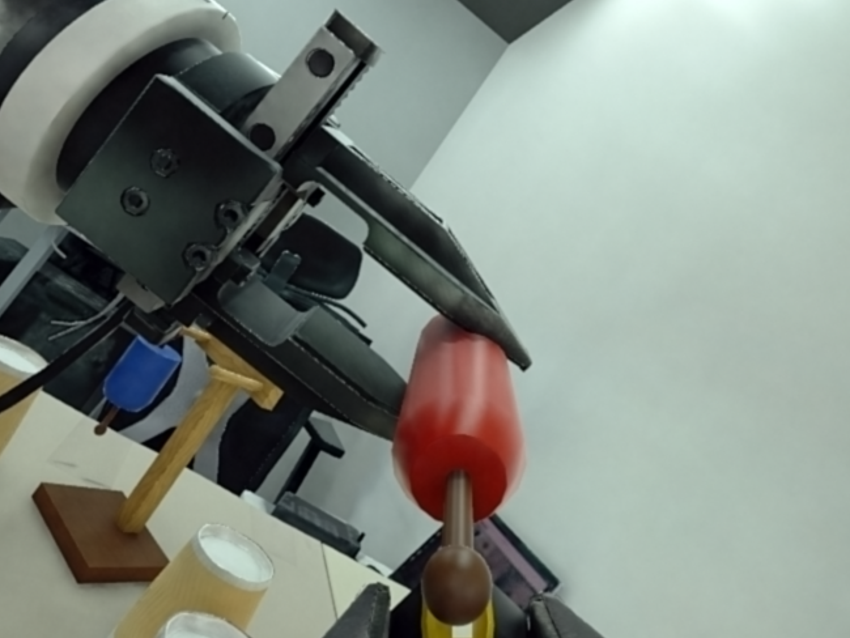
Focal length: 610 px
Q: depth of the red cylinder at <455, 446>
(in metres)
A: 0.101 m.
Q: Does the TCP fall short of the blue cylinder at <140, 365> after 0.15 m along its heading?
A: Yes.
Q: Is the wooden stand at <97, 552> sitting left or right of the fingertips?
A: Left.
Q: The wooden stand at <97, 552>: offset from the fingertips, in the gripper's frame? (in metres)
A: Left by 0.234 m, down by 0.226 m, forward by 0.257 m.
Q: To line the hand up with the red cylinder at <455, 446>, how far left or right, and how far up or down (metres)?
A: Right by 0.000 m, up by 0.025 m.
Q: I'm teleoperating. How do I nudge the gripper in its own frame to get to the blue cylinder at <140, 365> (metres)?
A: Left by 0.224 m, down by 0.123 m, forward by 0.323 m.
